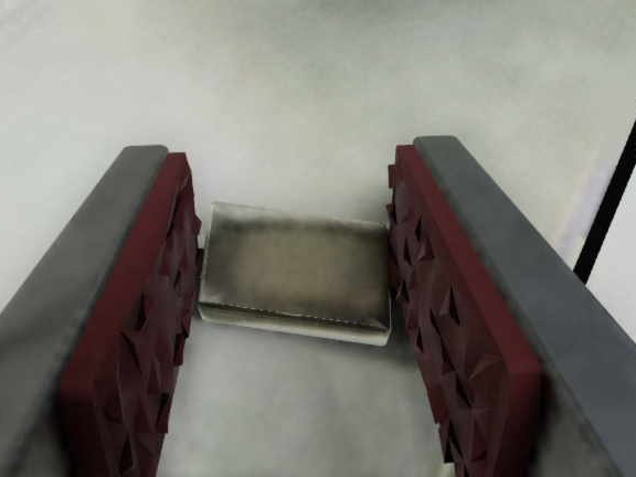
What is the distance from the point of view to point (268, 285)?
7.0 cm

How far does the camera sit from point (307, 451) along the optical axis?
0.066 metres

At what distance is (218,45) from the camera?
95 mm

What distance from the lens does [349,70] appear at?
93mm

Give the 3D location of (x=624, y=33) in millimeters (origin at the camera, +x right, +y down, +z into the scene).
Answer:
(51, -34, 98)

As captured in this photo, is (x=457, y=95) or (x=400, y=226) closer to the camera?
(x=400, y=226)

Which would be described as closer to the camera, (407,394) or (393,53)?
(407,394)

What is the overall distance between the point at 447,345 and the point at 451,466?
0.025 meters

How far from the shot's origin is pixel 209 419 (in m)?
0.068

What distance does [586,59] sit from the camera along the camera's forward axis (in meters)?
0.095

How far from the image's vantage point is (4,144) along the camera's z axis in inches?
3.34

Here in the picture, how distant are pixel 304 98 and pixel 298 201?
0.018 metres

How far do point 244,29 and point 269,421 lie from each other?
6.3 centimetres

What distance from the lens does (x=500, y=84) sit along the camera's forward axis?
0.092m

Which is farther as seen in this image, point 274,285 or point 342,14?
point 342,14

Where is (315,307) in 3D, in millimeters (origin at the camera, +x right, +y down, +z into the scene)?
(0, 8, 69)

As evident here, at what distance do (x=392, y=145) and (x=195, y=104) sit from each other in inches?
1.20
